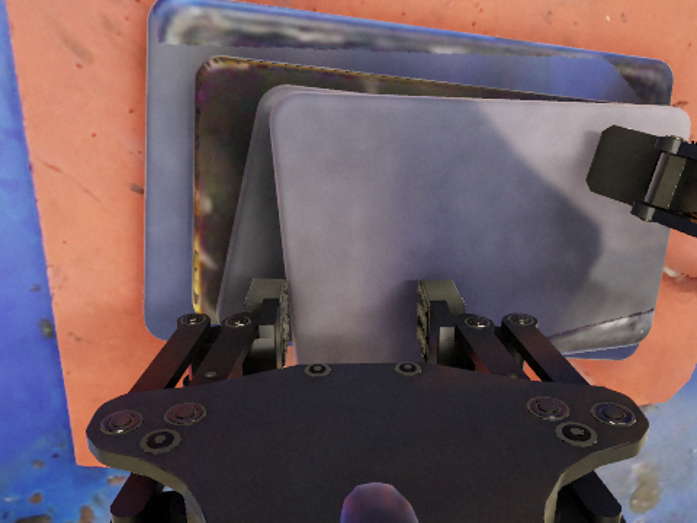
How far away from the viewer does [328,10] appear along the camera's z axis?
20.5 cm

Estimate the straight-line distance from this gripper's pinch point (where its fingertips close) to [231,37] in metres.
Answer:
0.08

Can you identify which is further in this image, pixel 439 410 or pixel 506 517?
pixel 439 410

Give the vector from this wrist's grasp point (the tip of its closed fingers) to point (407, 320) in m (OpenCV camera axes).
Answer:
(0.015, 0.005, 0.006)

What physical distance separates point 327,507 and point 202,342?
0.06 m

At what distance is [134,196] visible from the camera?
205mm

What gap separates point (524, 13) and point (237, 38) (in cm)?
9.7

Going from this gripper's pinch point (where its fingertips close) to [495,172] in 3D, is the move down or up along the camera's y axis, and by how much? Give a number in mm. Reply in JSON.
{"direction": "up", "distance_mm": 35}

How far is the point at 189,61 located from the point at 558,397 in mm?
129

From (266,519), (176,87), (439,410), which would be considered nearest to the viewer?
(266,519)

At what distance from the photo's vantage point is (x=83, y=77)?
7.49 inches

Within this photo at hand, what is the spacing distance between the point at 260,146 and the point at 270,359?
59 mm

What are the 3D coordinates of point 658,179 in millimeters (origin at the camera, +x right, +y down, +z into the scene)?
(69, -18, 155)

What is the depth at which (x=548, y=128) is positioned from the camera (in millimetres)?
183

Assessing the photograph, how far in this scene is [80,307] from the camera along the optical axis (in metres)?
0.21

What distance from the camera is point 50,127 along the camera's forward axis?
192 millimetres

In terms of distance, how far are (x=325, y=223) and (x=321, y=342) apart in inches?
1.29

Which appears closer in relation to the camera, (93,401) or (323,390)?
(323,390)

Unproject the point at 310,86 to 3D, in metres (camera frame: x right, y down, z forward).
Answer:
(-0.011, -0.048, 0.188)

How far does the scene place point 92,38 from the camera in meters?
0.19

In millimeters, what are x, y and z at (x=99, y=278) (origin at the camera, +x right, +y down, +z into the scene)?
(-77, 5, 210)

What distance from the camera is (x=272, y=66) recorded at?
183 millimetres

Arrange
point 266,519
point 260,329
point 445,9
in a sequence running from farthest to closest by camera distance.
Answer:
point 445,9 → point 260,329 → point 266,519

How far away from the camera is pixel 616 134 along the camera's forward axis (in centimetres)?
17.7

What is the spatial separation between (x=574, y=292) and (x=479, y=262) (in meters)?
0.04

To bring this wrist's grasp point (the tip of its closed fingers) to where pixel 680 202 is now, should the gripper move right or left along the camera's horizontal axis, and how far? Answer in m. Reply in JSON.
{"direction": "right", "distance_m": 0.073}

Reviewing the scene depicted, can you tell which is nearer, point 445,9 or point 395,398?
point 395,398
